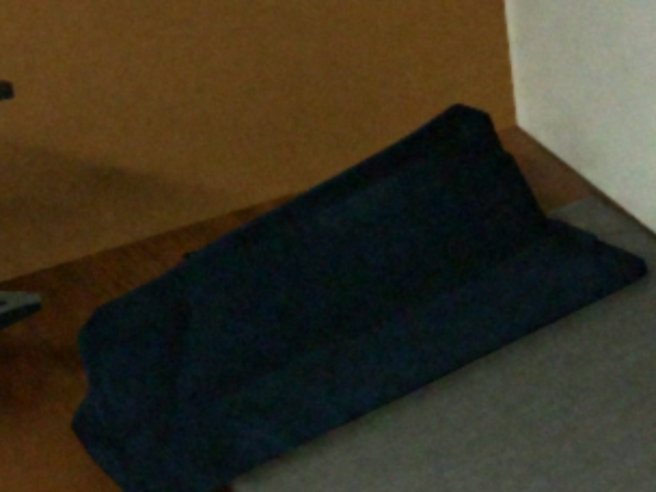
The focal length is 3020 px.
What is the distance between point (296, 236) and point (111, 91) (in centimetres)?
16.0

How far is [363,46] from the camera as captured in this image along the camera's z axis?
1610 millimetres

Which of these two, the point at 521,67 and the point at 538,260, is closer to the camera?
the point at 538,260

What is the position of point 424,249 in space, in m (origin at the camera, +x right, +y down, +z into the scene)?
(0.047, 0.002, 1.477)

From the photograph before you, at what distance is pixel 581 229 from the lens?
1492mm

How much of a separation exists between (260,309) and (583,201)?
195 millimetres

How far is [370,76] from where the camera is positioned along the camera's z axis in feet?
5.311

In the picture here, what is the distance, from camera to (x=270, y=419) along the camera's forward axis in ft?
4.543

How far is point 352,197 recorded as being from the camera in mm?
1473

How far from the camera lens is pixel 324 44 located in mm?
1600

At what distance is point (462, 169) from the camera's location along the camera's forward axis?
4.914 ft

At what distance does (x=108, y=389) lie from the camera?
140.4 centimetres

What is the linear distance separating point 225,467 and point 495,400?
0.129 metres

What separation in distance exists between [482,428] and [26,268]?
31.8 cm

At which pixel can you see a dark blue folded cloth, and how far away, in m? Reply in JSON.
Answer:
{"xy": [439, 216], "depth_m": 1.485}

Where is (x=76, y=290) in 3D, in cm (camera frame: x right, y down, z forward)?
(-13.0, 2.3, 155.9)
